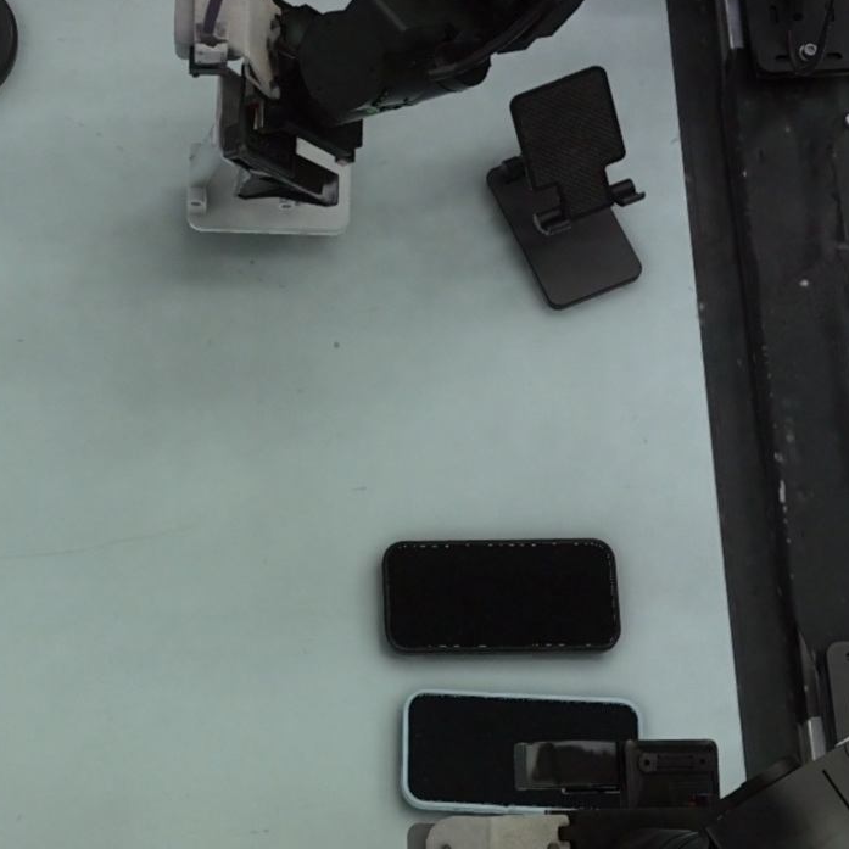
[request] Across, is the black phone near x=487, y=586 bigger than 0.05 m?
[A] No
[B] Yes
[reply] B
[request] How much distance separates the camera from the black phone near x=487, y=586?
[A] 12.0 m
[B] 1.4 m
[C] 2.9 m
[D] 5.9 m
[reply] B
